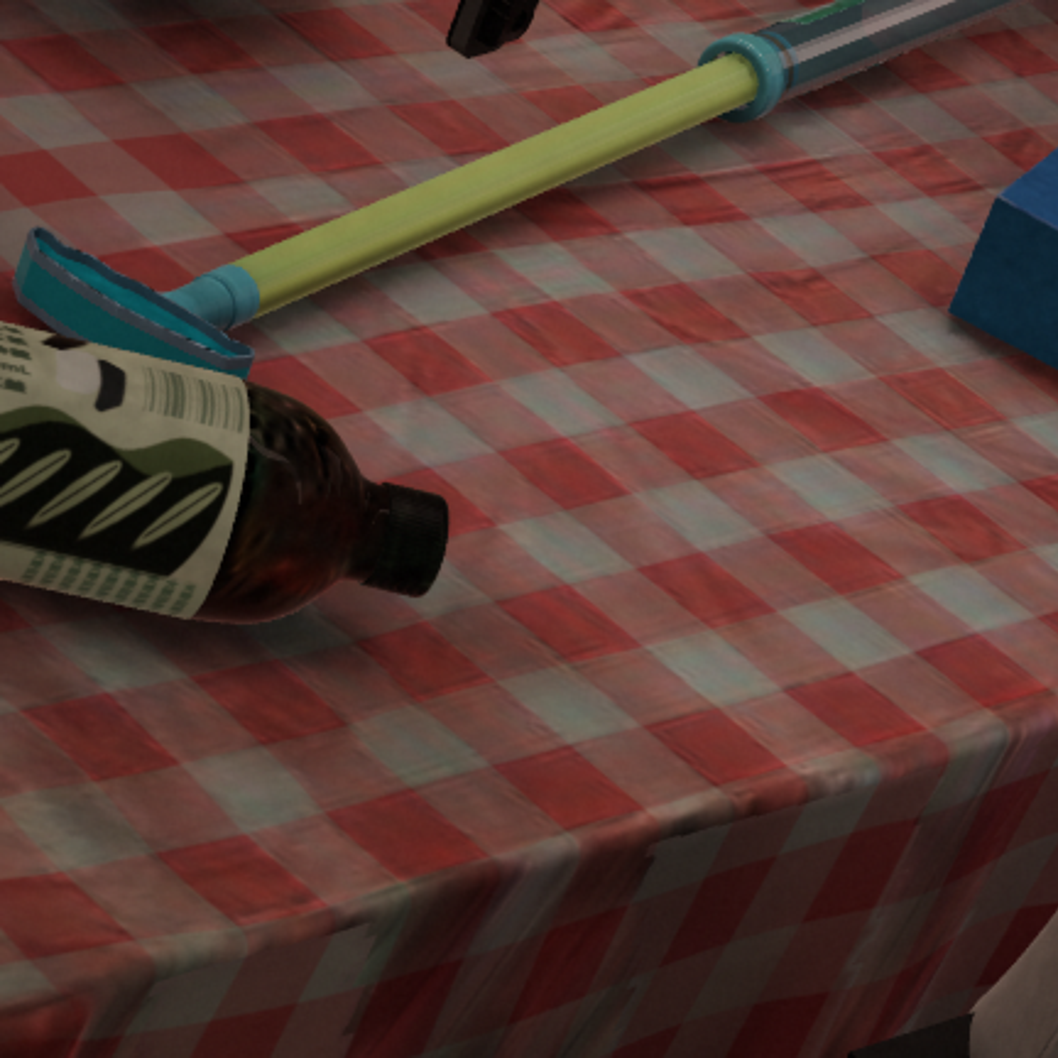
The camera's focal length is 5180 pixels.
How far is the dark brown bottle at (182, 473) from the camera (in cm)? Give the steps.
True size ≈ 6.5 cm
Edges: (153, 612), (205, 370)
Size in the image = √((205 − 153)² + (612 − 370)²) = 248 px
Depth = focal length × true size / size in the image = 5180 × 6.5 / 248 = 135.8 cm
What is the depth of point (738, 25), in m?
1.877
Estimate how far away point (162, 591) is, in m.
1.350
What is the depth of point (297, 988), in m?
1.298
